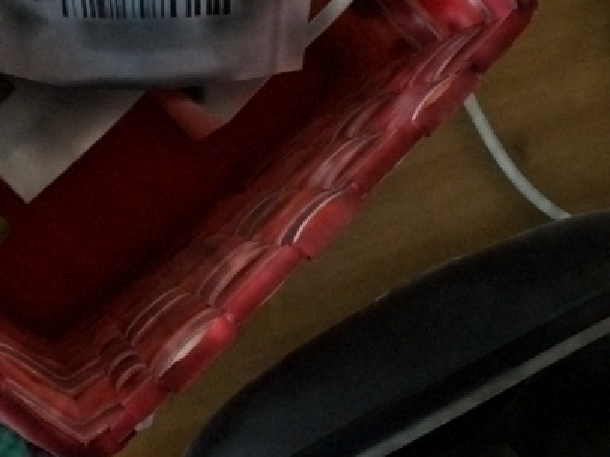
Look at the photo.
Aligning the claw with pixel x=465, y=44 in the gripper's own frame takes 2.1 inches right and 1.0 inches up.
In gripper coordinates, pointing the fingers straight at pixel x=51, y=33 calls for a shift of 1.4 inches left and 1.2 inches up.
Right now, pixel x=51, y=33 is 3.9 inches from the gripper tips.
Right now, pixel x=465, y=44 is 4.7 inches from the gripper tips.
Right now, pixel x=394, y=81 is 4.8 inches from the gripper tips.
